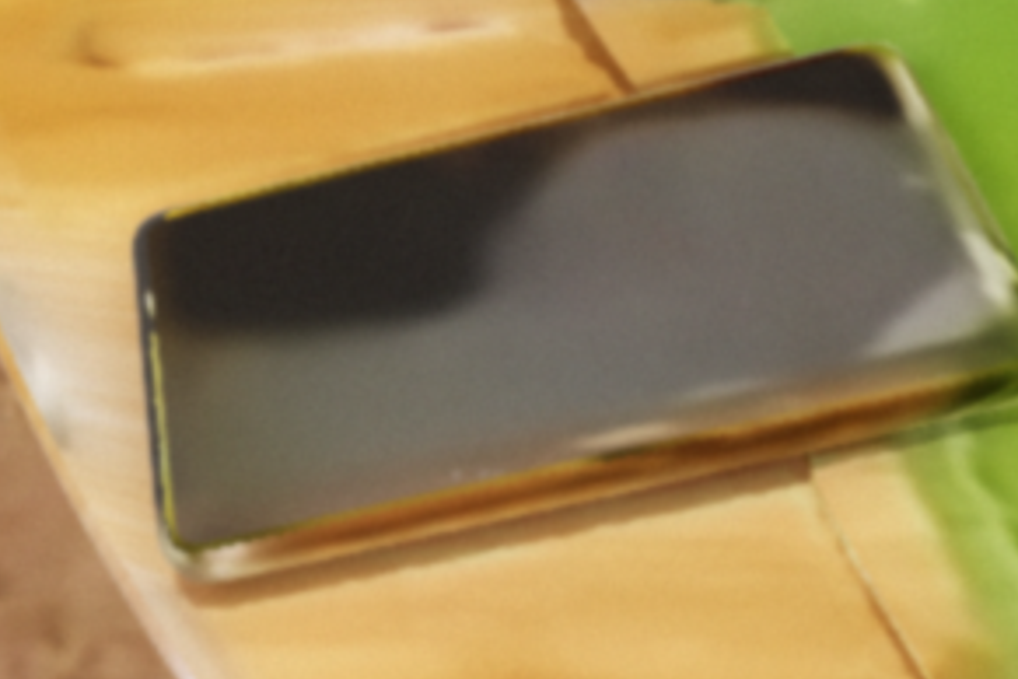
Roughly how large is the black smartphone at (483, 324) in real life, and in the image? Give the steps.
Real size ~ 15.6 cm
Edges: (144, 400), (989, 212)
Size in pixels = sqrt((989 - 144)**2 + (400 - 212)**2) = 866 px
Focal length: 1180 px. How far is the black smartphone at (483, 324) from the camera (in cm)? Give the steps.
Depth = focal length * real size / size in pixels = 1180 * 15.6 / 866 = 21.3 cm
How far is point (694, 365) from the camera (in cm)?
20.6
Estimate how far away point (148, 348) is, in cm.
22.6
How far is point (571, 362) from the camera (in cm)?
21.0
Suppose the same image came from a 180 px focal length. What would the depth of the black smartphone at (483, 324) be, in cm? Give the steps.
Depth = focal length * real size / size in pixels = 180 * 15.6 / 866 = 3.2 cm
